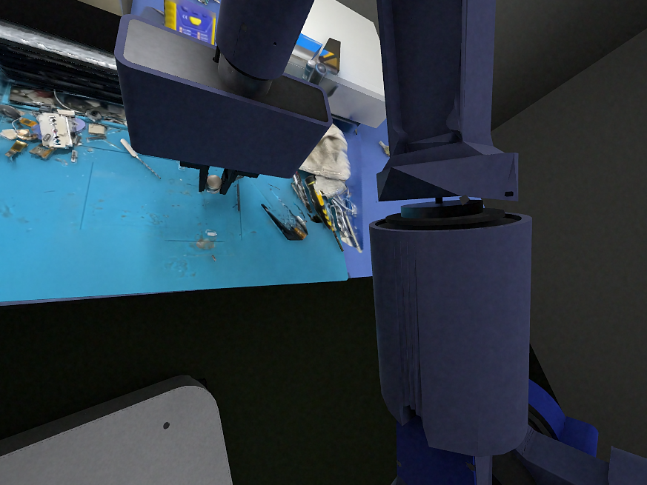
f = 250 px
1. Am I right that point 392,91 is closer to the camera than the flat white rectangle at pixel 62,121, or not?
Yes
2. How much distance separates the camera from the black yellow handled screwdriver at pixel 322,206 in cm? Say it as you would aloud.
Thirty-eight centimetres
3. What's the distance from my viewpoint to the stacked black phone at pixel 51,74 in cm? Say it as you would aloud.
Twenty-four centimetres
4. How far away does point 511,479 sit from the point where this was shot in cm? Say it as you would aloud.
Fifteen centimetres
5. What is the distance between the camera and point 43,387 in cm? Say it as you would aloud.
Sixty-six centimetres
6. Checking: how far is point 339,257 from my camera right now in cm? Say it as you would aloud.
Forty centimetres
